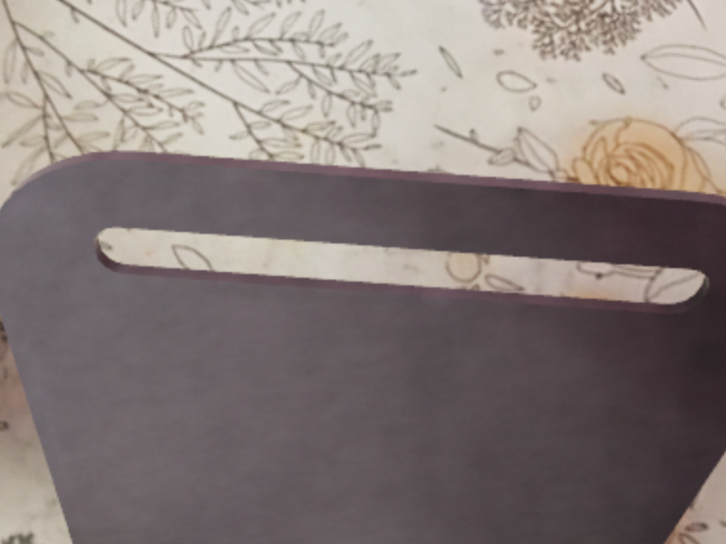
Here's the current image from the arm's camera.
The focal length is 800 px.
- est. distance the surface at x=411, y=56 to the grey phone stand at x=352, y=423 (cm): 13.2
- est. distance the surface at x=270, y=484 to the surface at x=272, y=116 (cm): 11.8
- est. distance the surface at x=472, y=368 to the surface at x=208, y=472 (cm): 2.7
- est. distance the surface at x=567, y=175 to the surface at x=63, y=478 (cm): 13.4
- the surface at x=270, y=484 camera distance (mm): 72
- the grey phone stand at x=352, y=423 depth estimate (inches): 2.6
